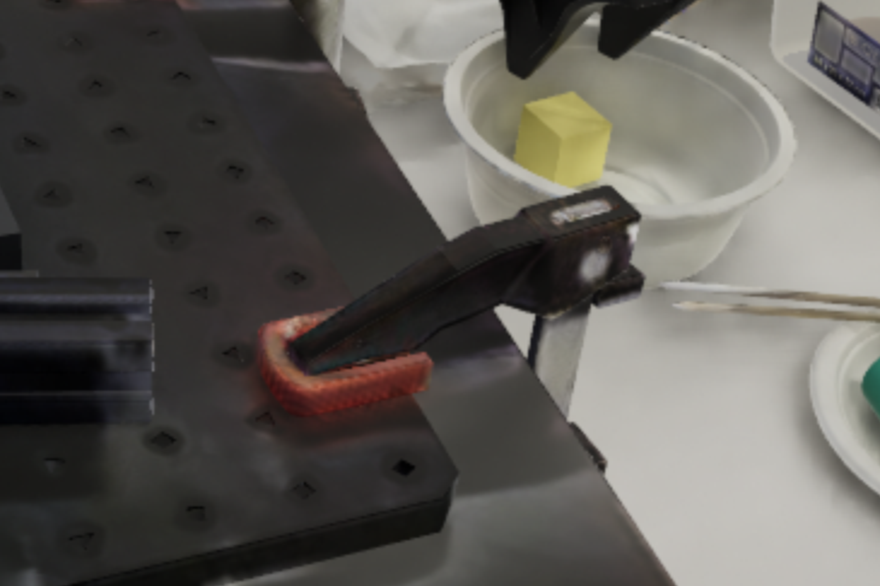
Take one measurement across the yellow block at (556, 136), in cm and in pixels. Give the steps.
Actual span ≈ 4.1 cm
Edges: (518, 129), (607, 147)
Apparent span = √((607 - 518)² + (147 - 129)²) = 91 px
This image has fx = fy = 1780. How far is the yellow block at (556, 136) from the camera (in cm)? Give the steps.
Distance = focal length × actual span / apparent span = 1780 × 4.1 / 91 = 80.2 cm
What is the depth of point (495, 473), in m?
0.449
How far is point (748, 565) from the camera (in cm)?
64.6
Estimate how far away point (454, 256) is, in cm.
44.5
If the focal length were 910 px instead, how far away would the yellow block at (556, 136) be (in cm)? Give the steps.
Distance = focal length × actual span / apparent span = 910 × 4.1 / 91 = 41.0 cm
